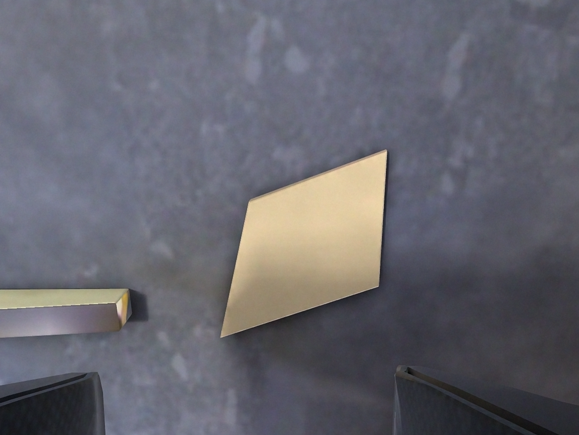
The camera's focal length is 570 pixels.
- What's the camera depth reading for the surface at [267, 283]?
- Approximately 5.1 inches.
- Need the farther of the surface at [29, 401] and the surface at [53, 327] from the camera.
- The surface at [53, 327] lies farther out.
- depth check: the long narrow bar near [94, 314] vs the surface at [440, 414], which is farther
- The long narrow bar near [94, 314].
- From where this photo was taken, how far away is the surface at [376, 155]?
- 4.8 inches from the camera.
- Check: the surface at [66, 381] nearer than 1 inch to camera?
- no
